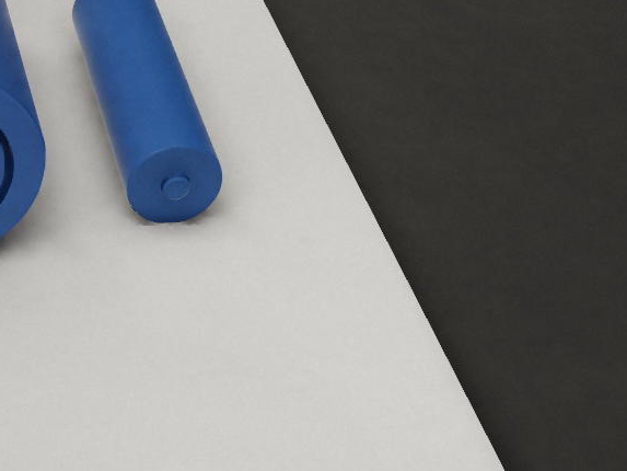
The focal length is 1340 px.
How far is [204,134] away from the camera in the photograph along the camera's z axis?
0.20m

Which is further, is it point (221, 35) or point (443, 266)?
point (221, 35)

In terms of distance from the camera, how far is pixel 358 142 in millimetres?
242

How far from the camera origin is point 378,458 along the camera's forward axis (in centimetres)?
17.6

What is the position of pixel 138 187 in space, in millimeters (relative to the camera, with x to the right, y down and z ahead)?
(-26, -7, 198)

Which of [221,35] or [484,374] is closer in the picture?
[484,374]

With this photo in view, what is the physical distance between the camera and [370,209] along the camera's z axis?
0.22 meters

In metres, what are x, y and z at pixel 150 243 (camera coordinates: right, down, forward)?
(-0.024, 0.001, 0.200)

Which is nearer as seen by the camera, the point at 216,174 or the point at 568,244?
the point at 216,174

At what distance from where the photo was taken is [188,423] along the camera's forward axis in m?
0.17

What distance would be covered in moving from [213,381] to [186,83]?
0.06m

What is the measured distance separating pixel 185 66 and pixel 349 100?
0.03 meters

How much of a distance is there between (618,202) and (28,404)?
0.12 meters

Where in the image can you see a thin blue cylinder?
(154,99)

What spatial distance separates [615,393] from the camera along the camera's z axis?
0.20 metres

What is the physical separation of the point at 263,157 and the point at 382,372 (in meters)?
0.05

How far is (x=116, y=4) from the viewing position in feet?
0.73

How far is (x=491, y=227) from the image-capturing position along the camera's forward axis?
0.756 feet
